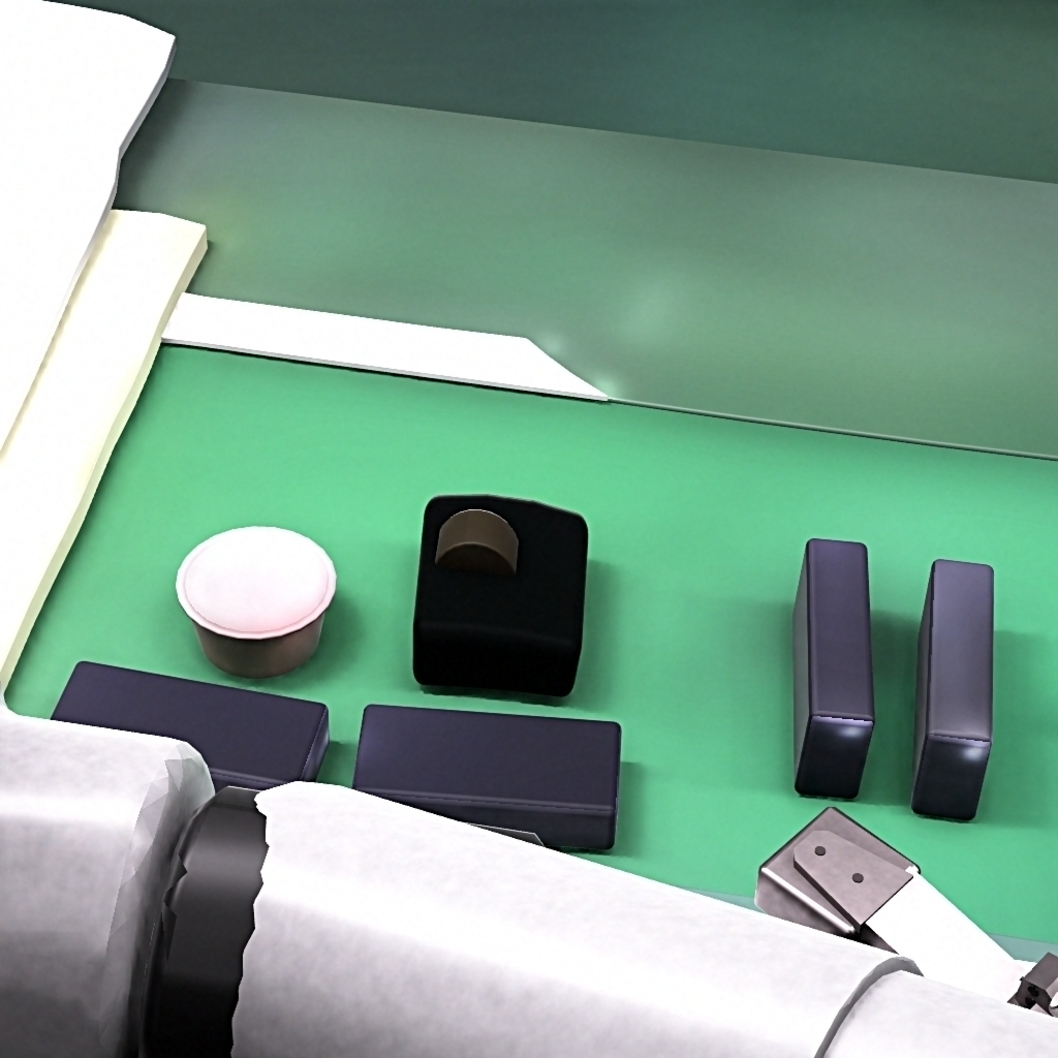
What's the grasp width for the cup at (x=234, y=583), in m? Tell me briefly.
0.08 meters or so.

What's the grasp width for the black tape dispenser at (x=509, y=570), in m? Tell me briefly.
0.09 meters or so.

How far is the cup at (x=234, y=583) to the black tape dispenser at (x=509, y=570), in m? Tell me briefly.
approx 0.15 meters

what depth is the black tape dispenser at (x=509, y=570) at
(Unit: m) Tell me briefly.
1.25 meters from the camera.

